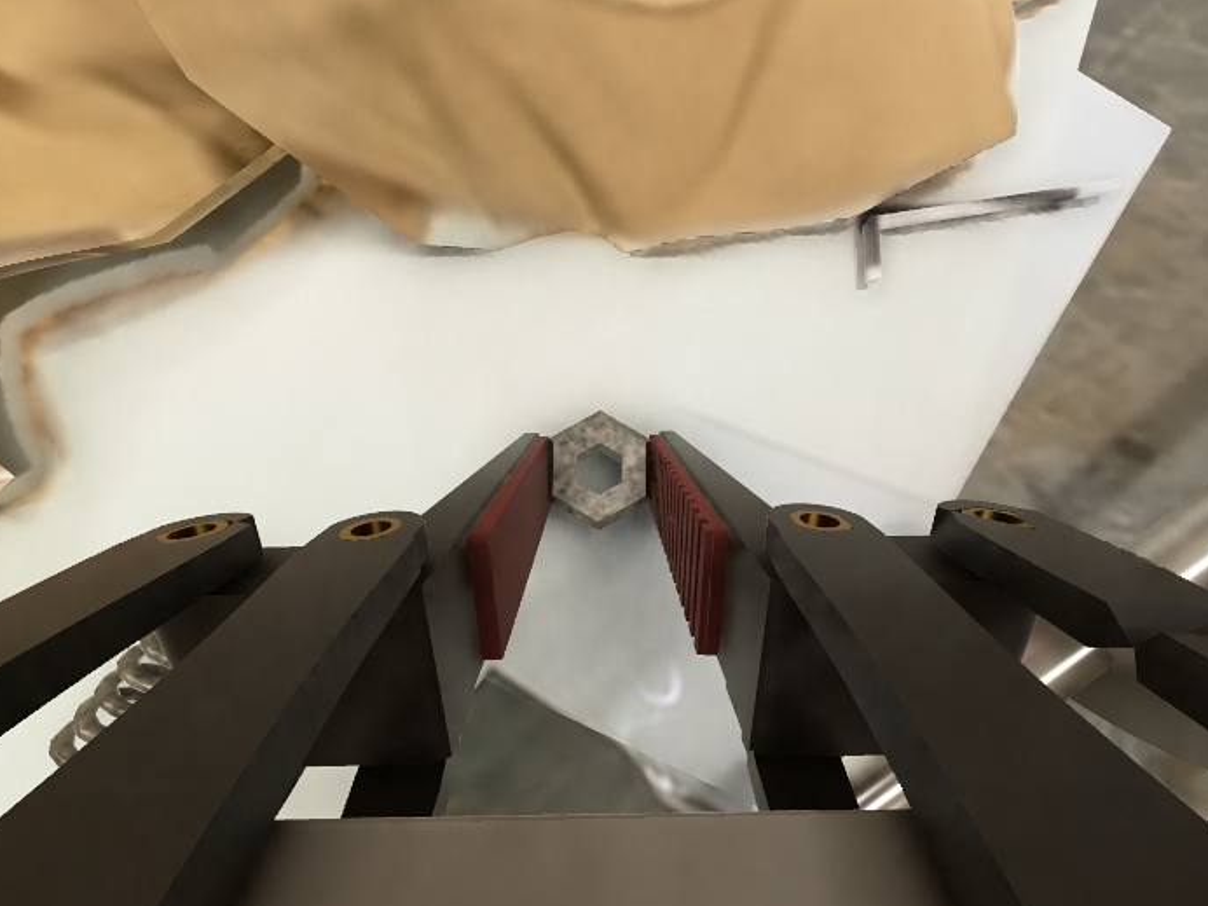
need width of the metal hex nut
In m, please. Just the number.
=> 0.030
